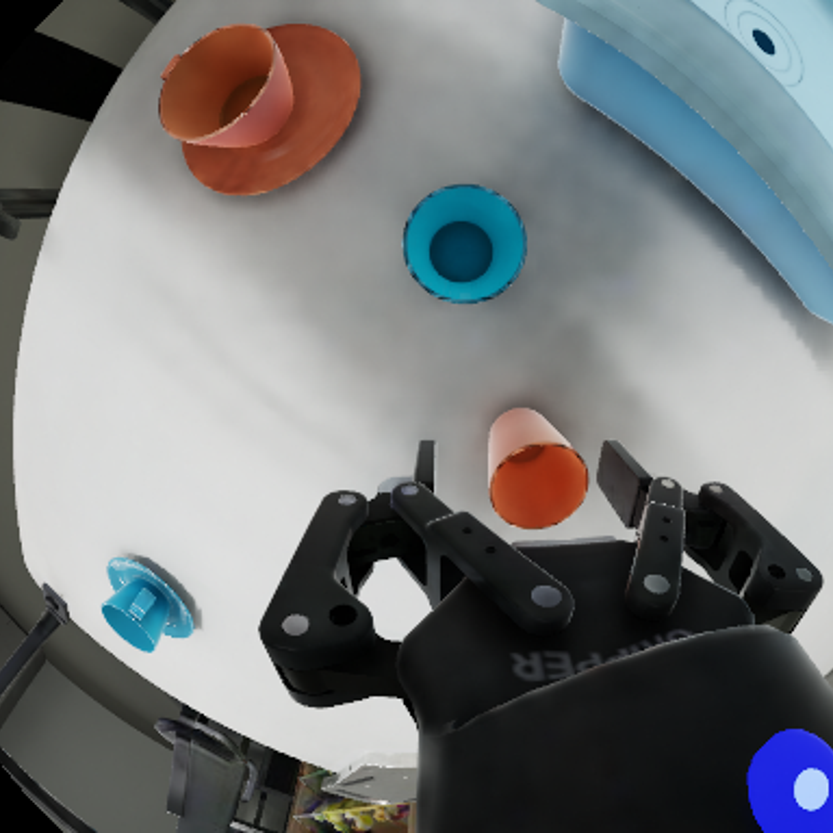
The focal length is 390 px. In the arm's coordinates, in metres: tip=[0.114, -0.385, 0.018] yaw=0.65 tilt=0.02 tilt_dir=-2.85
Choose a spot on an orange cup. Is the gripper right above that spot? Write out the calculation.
Orange cup: pixel (517, 476)
Where the gripper would land: (509, 428)
Gap right in the image ≈ 0.004 m
Gap up in the image ≈ -0.021 m
Image right, in the arm's axes = (cos(yaw), sin(yaw)) = (cos(0.65), sin(0.65)) = (0.796, 0.605)
Image up, in the arm's axes = (-sin(yaw), cos(yaw)) = (-0.605, 0.796)
Move = gap right · image right + gap up · image up = 0.004 · (0.796, 0.605) + (-0.021) · (-0.605, 0.796) = (0.016, -0.014) m
Goal = tip + move = (0.114, -0.385) + (0.016, -0.014) = (0.130, -0.399) m
Length of the move = √(0.016² + (-0.014)²) = 0.021 m
Lined up (within 0.02 m)? 0.021 ≥ 0.02, so no
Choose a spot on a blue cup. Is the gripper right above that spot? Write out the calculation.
Blue cup: pixel (480, 241)
Where the gripper would land: (509, 428)
Gap right in the image ≈ -0.018 m
Gap up in the image ≈ 0.089 m
Image right, in the arm's axes = (cos(yaw), sin(yaw)) = (cos(0.65), sin(0.65)) = (0.796, 0.605)
Image up, in the arm's axes = (-sin(yaw), cos(yaw)) = (-0.605, 0.796)
Move = gap right · image right + gap up · image up = -0.018 · (0.796, 0.605) + 0.089 · (-0.605, 0.796) = (-0.068, 0.060) m
Goal = tip + move = (0.114, -0.385) + (-0.068, 0.060) = (0.046, -0.325) m
Length of the move = √((-0.068)² + 0.060²) = 0.091 m
Lined up (within 0.02 m)? 0.091 ≥ 0.02, so no
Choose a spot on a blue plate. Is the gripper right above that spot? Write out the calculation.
Blue plate: pixel (176, 619)
Where the gripper would land: (509, 428)
Gap right in the image ≈ -0.271 m
Gap up in the image ≈ -0.191 m
Image right, in the arm's axes = (cos(yaw), sin(yaw)) = (cos(0.65), sin(0.65)) = (0.796, 0.605)
Image up, in the arm's axes = (-sin(yaw), cos(yaw)) = (-0.605, 0.796)
Move = gap right · image right + gap up · image up = -0.271 · (0.796, 0.605) + (-0.191) · (-0.605, 0.796) = (-0.100, -0.316) m
Goal = tip + move = (0.114, -0.385) + (-0.100, -0.316) = (0.014, -0.701) m
Length of the move = √((-0.100)² + (-0.316)²) = 0.331 m
Lined up (within 0.02 m)? 0.331 ≥ 0.02, so no
